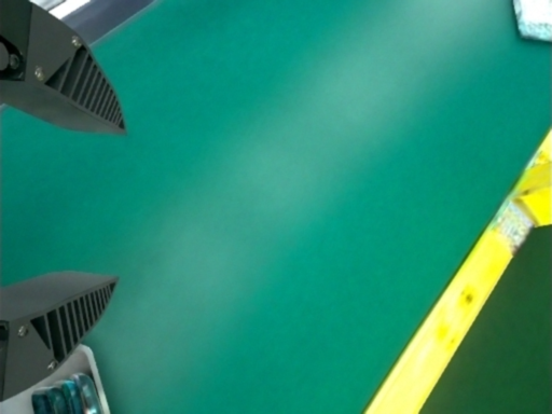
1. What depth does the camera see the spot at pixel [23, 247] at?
The camera is 0.264 meters from the spot at pixel [23, 247].
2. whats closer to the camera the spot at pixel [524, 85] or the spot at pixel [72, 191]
It's the spot at pixel [72, 191].
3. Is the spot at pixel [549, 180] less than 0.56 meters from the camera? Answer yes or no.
yes
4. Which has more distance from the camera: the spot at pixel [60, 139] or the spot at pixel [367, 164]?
The spot at pixel [367, 164] is more distant.
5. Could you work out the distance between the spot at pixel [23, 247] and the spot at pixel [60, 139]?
0.078 meters or so.
